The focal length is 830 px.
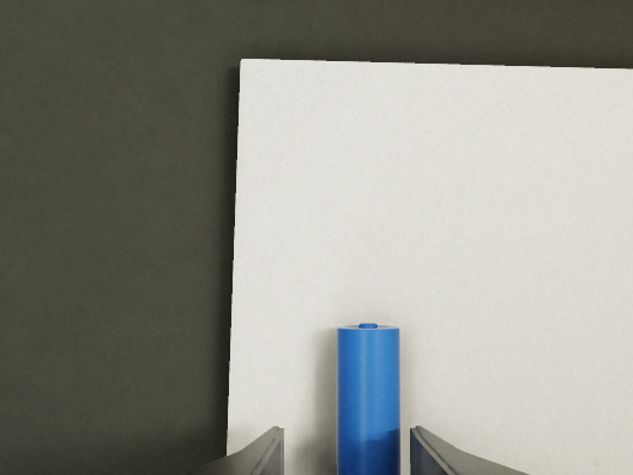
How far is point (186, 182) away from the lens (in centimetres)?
20.7

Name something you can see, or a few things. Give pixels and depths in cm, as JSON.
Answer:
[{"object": "thin blue cylinder", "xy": [369, 437], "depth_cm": 18.3}]

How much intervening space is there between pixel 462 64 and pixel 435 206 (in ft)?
0.125

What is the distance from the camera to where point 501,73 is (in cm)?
20.0

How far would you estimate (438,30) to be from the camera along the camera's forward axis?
20.8 cm

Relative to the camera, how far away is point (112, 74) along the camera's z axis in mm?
208

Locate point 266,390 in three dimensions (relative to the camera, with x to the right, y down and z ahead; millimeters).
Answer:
(-12, 36, 198)

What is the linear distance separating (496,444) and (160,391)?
8.2 cm

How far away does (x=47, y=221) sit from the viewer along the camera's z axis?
0.207 meters

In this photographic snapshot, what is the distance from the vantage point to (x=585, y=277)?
0.649ft

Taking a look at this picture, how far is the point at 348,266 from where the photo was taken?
19.9cm

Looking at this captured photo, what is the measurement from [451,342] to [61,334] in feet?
0.314

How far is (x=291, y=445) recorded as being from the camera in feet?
0.648

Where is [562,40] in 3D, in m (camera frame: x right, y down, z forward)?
(0.062, -0.050, 0.207)

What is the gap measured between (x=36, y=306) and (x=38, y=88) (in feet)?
0.180
